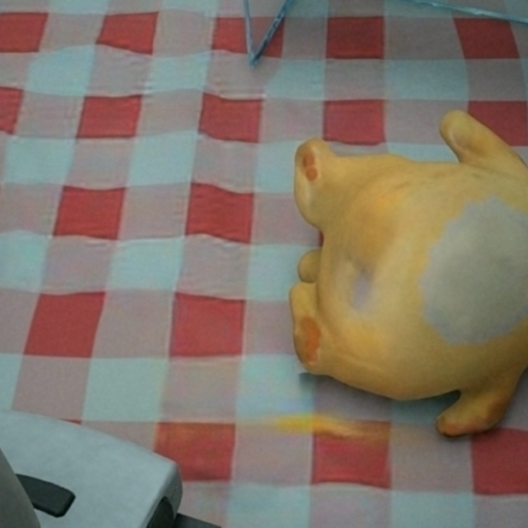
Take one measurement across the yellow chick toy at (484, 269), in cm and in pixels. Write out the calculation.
Physical size ≈ 12.6 cm
Opposite edges: (436, 395), (525, 163)
Size in the image = √((525 - 436)² + (395 - 163)²) = 248 px
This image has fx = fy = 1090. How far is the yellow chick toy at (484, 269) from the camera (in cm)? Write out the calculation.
Distance from the camera = focal length · physical size / size in the image = 1090 · 12.6 / 248 = 55.4 cm
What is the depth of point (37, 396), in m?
0.59
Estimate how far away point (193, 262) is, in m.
0.65
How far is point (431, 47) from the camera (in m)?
0.76
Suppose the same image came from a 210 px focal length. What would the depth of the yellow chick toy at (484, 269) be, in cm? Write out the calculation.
Distance from the camera = focal length · physical size / size in the image = 210 · 12.6 / 248 = 10.7 cm
